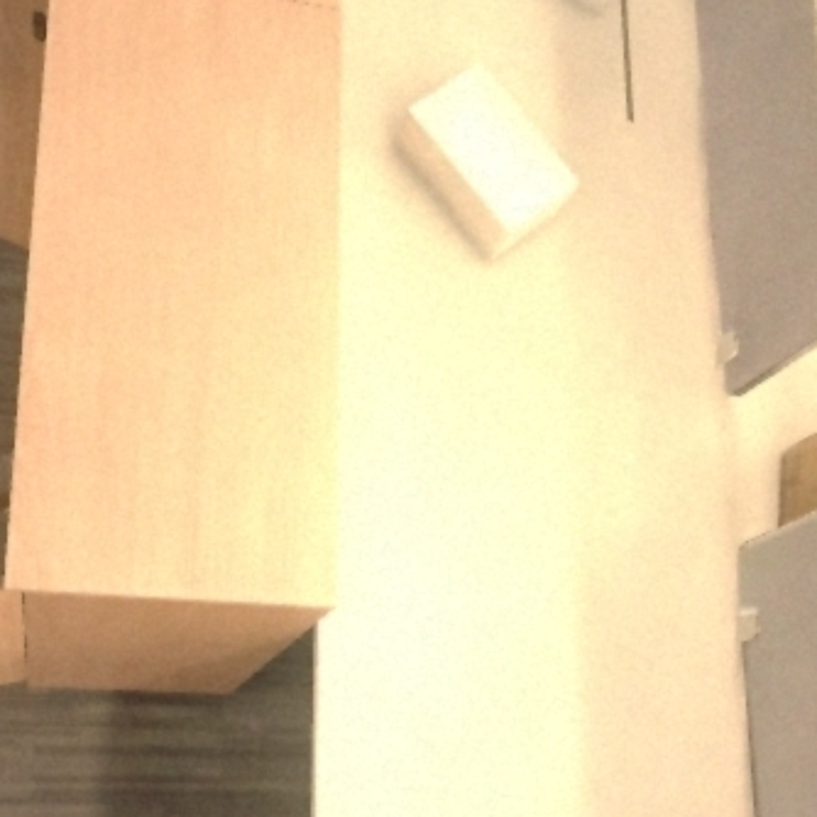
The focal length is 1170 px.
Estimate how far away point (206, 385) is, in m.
1.526
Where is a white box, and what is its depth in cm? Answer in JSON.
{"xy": [524, 184], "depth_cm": 180.6}
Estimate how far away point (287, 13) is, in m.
1.691
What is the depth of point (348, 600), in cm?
166.6
